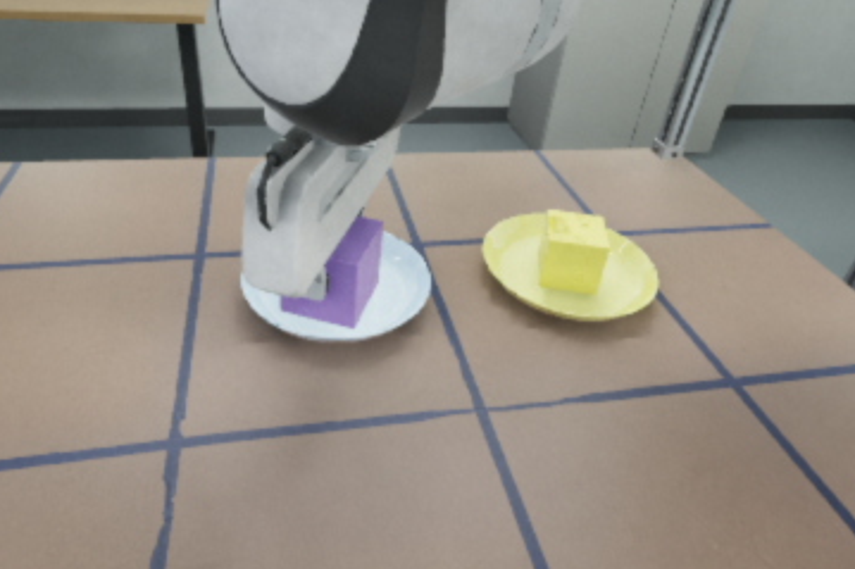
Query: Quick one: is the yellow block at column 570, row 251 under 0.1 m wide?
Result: Yep
